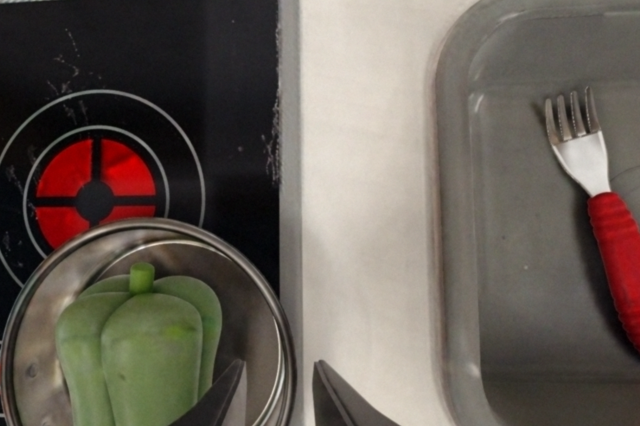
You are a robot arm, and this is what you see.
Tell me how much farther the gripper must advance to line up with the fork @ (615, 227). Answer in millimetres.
90 mm.

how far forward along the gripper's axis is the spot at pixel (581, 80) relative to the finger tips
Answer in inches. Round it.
6 in from the fingertips.

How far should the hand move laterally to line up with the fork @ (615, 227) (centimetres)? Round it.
16 cm right.

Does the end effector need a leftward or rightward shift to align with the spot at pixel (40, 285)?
Going by the photo, left.

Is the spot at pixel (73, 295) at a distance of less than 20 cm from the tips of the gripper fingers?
Yes

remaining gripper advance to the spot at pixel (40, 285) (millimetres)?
31 mm forward.

